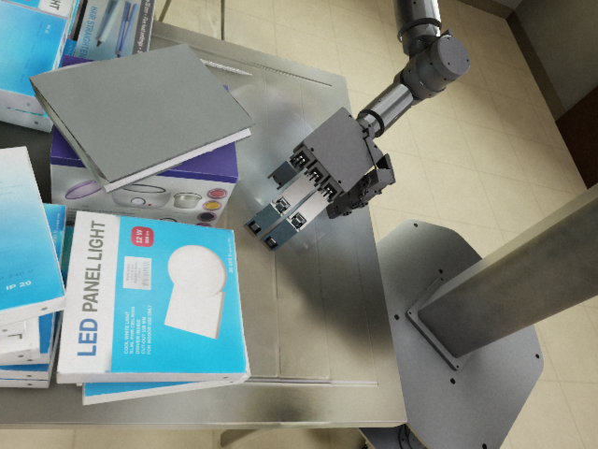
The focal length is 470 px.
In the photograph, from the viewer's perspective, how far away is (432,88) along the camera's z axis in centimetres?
75.1

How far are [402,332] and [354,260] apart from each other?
39.0 centimetres

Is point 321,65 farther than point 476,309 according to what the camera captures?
Yes

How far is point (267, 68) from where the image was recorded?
96.8 cm

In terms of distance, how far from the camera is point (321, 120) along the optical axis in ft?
3.117

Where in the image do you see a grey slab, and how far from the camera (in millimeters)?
(150, 125), 540 millimeters

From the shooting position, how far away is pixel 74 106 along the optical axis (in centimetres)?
51.3

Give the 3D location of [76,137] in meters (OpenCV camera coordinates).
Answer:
(-0.234, -0.091, 0.493)

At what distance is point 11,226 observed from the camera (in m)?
0.412

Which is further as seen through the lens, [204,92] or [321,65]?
[321,65]

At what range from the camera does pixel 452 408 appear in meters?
1.050

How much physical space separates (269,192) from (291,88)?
27.8cm

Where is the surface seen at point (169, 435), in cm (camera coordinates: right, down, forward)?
(-32.3, 52.5, 117.6)

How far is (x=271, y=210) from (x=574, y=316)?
1.857 metres

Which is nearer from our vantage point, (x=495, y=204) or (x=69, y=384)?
(x=69, y=384)

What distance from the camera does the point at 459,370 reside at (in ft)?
3.643

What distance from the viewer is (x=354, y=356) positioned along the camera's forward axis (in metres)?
0.701

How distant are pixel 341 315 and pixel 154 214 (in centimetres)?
31.7
